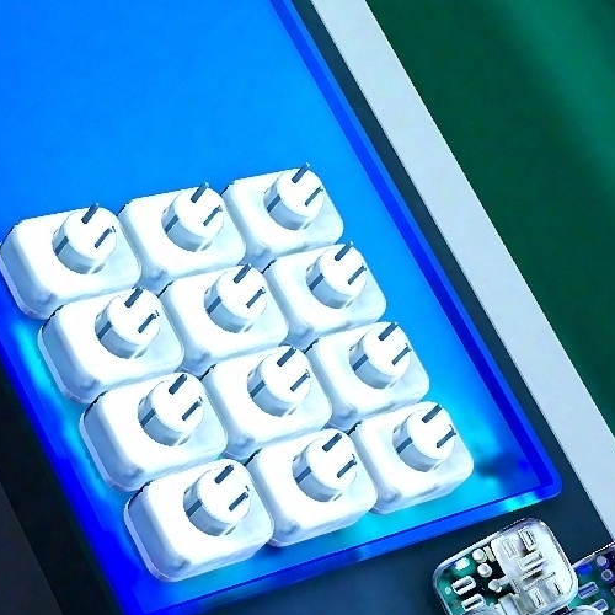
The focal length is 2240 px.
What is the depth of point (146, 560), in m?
1.329
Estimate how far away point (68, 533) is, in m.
2.255
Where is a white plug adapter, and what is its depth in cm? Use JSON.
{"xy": [59, 268], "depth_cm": 138.0}
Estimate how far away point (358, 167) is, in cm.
159.1
